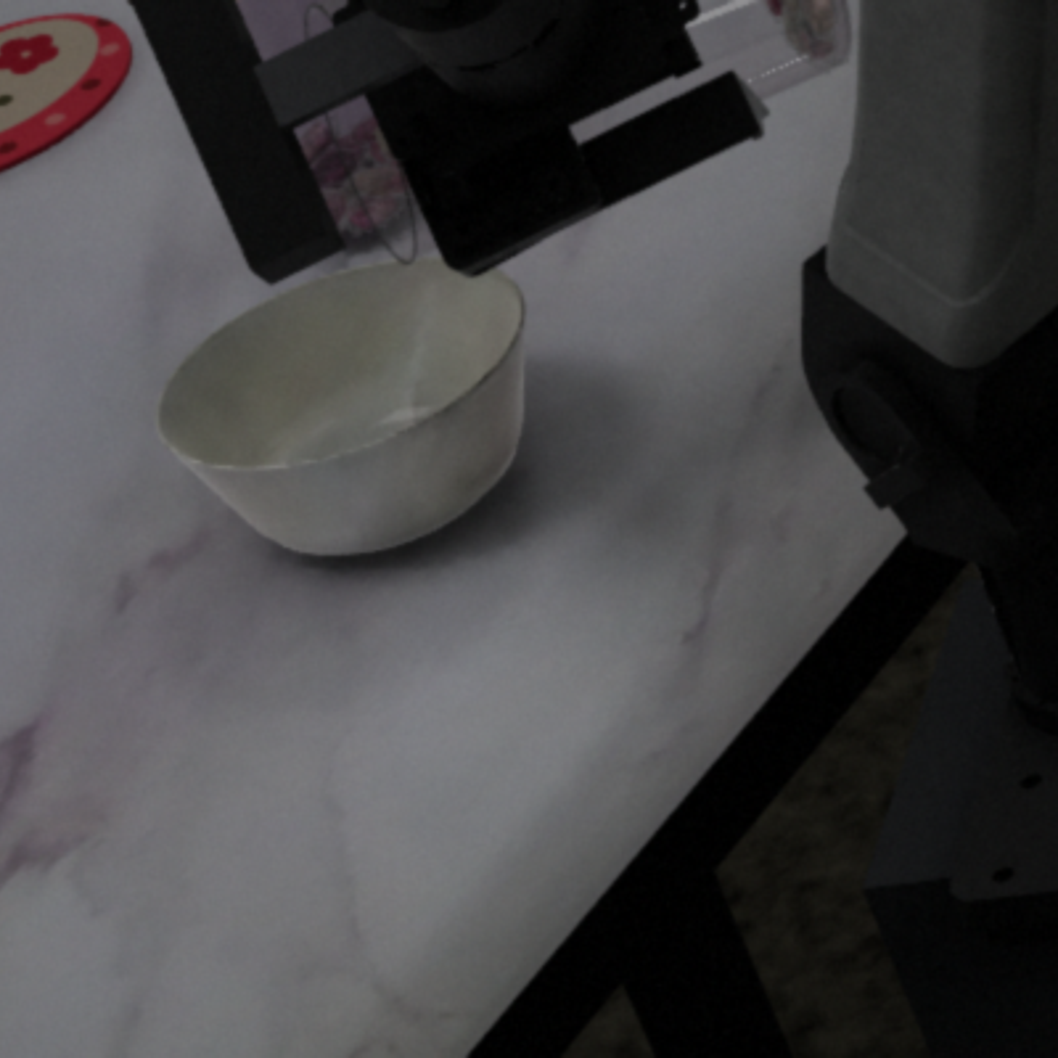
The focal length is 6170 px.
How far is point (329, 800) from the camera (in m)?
1.81
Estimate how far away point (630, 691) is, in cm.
179.8
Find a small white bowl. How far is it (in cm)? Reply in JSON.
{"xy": [406, 353], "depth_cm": 196.4}
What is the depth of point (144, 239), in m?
2.14
